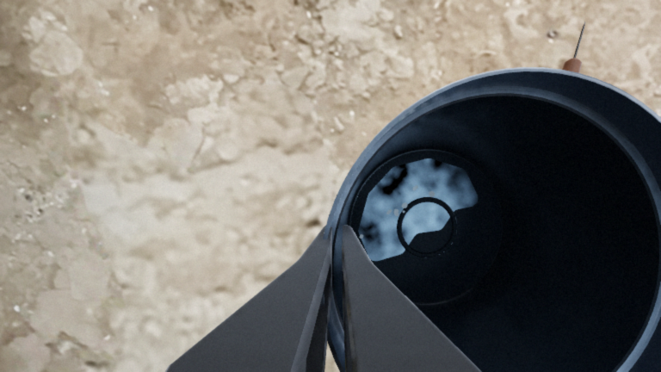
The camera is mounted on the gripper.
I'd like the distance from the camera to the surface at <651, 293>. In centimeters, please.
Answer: 11.7 centimeters.
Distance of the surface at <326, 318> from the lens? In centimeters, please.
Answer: I'd say 9.4 centimeters.
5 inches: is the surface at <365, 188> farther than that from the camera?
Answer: yes
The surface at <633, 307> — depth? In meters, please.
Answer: Depth: 0.121 meters.
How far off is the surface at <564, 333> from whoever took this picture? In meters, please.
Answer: Looks like 0.138 meters.
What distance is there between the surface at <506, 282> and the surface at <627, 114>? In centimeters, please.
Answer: Straight line: 11.6 centimeters.
